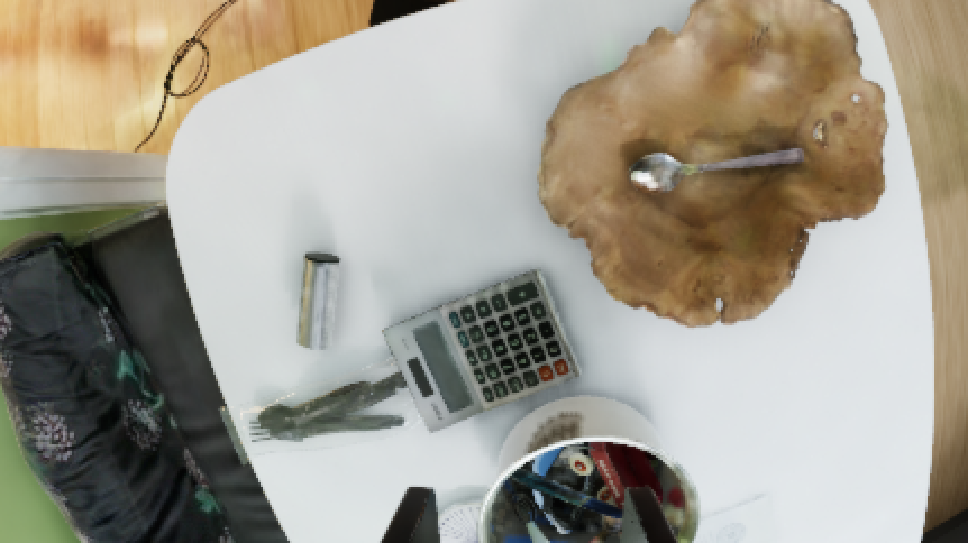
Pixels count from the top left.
I need to move sideways to line up with the brown wooden bowl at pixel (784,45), and the move is 21.1 centimetres right.
Measured at the fingertips, my distance to the silver spoon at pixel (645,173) is 32.7 centimetres.
The arm brings its fingertips to the silver cylinder by translating the gripper 18.8 centimetres left, 0.5 centimetres up and 28.8 centimetres forward.
The separation between the fingertips and the grey plastic cutlery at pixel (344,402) measures 36.6 centimetres.
Pointing the fingers straight at the spot at pixel (632,173) calls for a shift of 8.0 centimetres right and 11.7 centimetres up.
